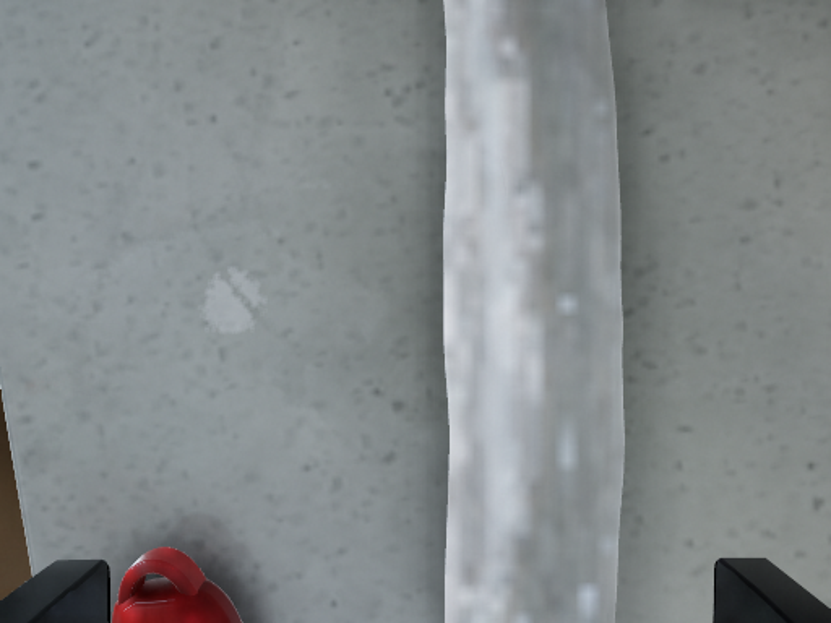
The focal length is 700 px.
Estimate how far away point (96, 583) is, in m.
0.096
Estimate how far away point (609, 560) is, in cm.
16.8
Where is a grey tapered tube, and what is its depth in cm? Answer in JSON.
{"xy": [542, 185], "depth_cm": 15.9}
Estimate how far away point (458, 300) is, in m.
0.176
